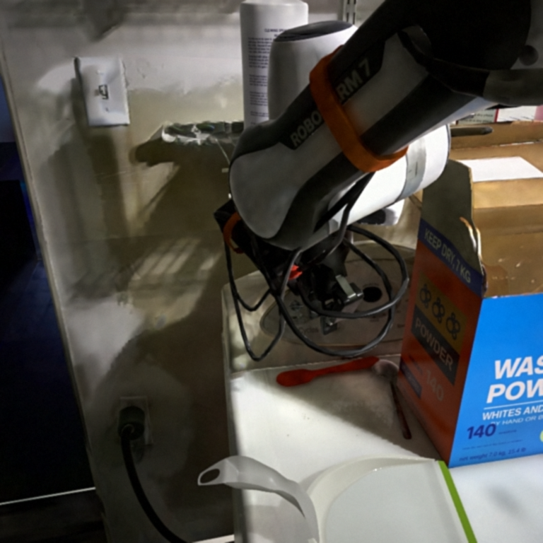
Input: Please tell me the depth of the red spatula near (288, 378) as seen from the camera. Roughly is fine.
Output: 77 centimetres.
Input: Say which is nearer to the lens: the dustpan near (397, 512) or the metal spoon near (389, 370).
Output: The dustpan.
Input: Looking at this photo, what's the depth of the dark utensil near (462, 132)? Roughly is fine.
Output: 64 centimetres.
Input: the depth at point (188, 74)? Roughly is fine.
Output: 92 centimetres.
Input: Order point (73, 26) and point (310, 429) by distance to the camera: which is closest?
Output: Point (310, 429).
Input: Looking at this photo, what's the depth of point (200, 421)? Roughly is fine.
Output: 127 centimetres.
